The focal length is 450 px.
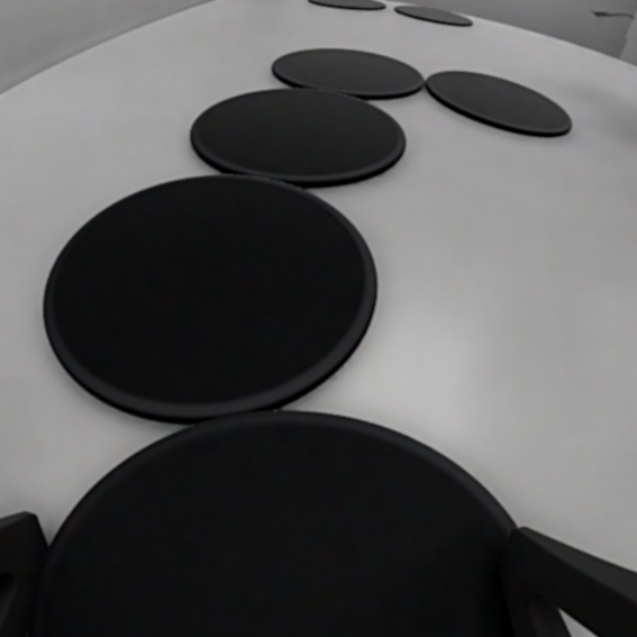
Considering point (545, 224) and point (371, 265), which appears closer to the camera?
point (371, 265)

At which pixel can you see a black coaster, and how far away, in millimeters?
(478, 96), 267 millimeters

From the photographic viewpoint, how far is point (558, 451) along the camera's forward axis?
0.355 ft

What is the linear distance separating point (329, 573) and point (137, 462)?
50 mm

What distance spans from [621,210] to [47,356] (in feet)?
0.858

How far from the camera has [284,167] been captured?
0.600 ft

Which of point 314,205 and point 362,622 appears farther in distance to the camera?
point 314,205

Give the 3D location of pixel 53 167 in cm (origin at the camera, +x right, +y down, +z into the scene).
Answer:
(-13.2, -7.1, 18.5)

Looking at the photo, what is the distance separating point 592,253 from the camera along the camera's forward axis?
166 millimetres

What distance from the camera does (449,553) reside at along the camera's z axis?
8.7 centimetres

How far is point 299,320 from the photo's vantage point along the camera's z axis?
12.8 centimetres

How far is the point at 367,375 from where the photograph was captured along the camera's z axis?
123mm

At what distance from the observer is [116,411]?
4.28 inches

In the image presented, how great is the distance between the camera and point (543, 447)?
109 millimetres

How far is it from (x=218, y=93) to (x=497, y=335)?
0.724 feet

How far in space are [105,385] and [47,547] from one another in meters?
0.045

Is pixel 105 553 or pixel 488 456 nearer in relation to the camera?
pixel 105 553

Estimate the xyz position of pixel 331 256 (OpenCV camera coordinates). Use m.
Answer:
(0.005, -0.021, 0.147)
